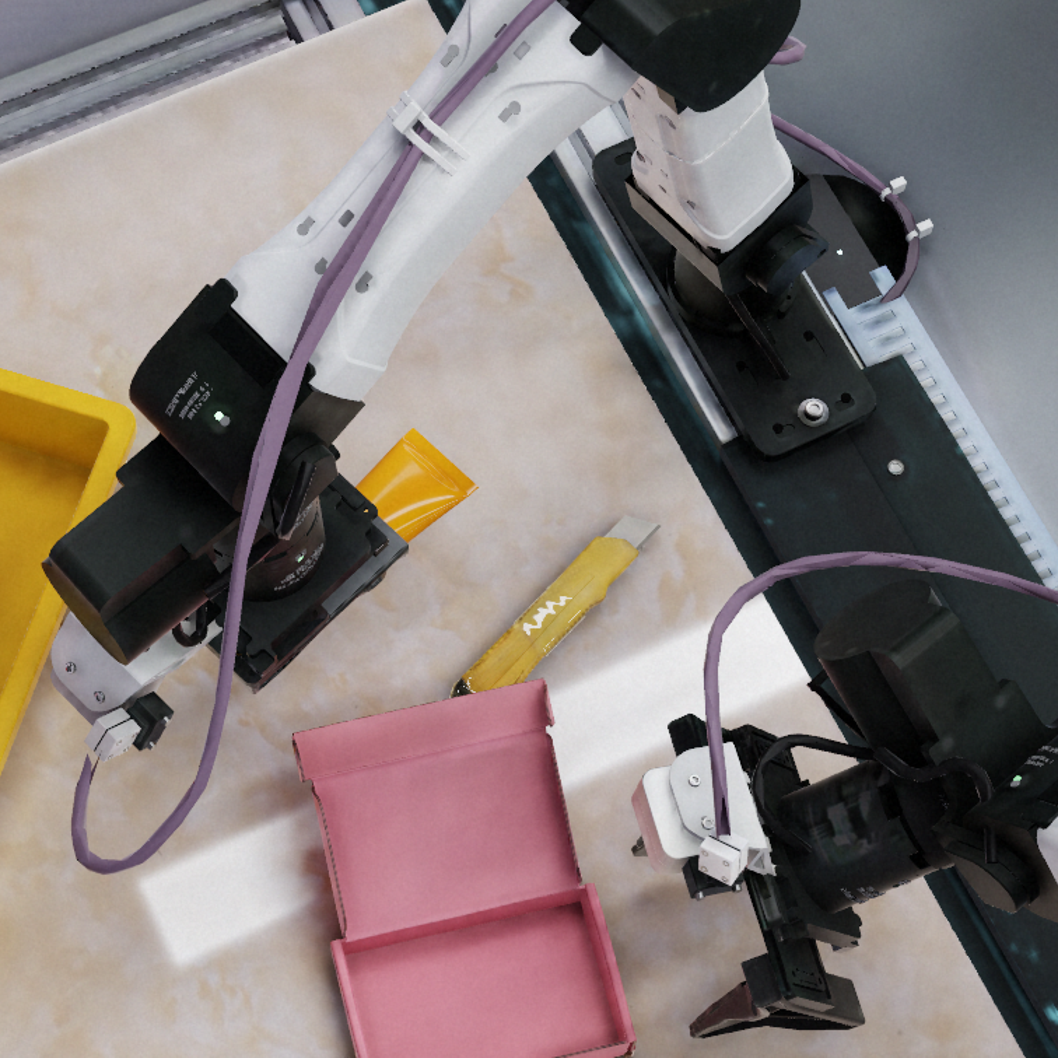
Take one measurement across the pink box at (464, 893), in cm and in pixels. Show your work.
Physical size ≈ 12.2 cm
Edge pixels: (338, 922), (579, 868)
Size in pixels = sqrt((579 - 338)^2 + (922 - 868)^2) = 247 px
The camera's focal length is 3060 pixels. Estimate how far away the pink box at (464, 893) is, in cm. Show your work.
Depth = focal length * physical size / size in pixels = 3060 * 12.2 / 247 = 151.1 cm
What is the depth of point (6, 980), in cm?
148.2
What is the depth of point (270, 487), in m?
1.238
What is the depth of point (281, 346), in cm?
122.3
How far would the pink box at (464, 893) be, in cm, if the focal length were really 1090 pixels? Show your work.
Depth = focal length * physical size / size in pixels = 1090 * 12.2 / 247 = 53.8 cm
